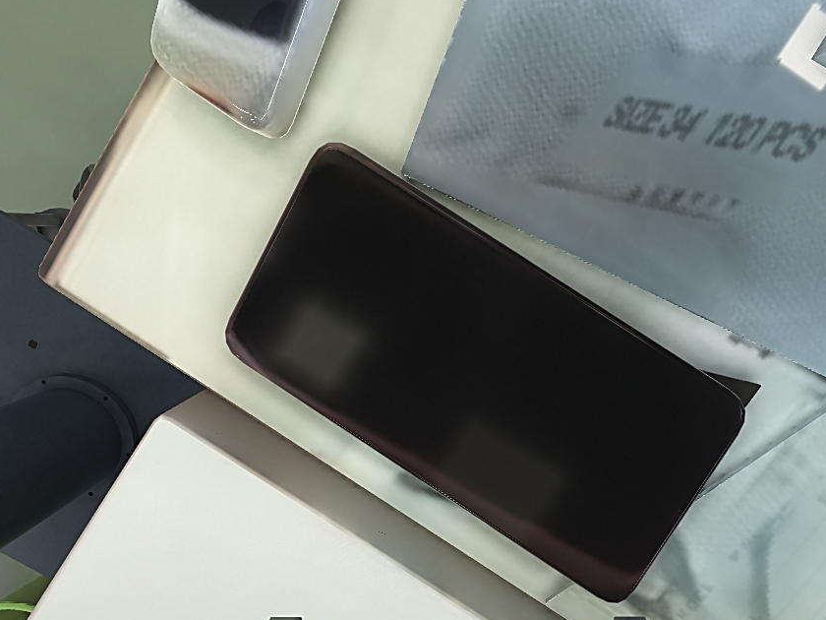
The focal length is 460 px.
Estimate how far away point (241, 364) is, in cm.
15.2
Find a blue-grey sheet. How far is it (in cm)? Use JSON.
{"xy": [595, 9], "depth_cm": 13.2}
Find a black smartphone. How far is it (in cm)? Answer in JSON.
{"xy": [617, 476], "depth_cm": 14.3}
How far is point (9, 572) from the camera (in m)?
1.02
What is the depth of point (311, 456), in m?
0.16
